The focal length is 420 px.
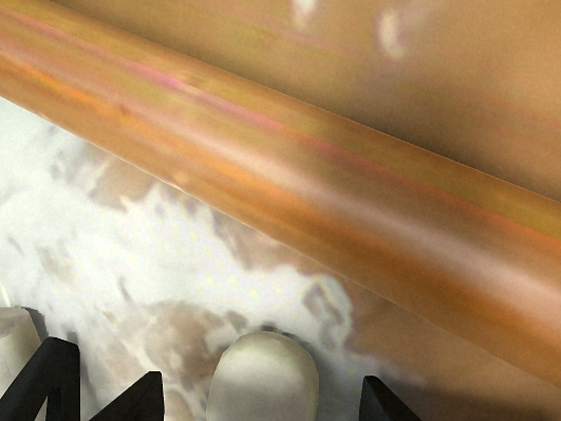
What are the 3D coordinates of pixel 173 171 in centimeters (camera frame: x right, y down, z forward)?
(-2.0, -0.7, 7.8)

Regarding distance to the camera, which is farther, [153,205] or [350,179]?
[153,205]

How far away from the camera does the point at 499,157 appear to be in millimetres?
76

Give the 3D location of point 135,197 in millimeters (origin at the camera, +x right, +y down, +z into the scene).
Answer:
(-40, -4, 118)

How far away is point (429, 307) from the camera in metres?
0.064

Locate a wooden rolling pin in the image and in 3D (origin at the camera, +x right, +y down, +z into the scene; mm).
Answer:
(537, 316), at (35, 14, 57)

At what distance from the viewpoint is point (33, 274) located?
0.151 metres

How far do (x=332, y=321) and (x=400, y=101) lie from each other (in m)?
0.053

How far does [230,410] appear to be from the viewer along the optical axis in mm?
97

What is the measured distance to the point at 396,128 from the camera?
0.269 feet

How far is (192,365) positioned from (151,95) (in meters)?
0.086

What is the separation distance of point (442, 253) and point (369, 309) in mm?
40

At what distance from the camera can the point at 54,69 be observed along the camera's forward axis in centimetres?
8.3

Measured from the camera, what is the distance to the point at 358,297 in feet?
0.318

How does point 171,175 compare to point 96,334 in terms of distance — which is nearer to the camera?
point 171,175

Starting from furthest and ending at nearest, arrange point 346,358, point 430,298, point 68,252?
point 68,252 > point 346,358 > point 430,298

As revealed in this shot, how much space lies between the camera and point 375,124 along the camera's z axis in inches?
3.28

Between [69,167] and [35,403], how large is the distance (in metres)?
0.074
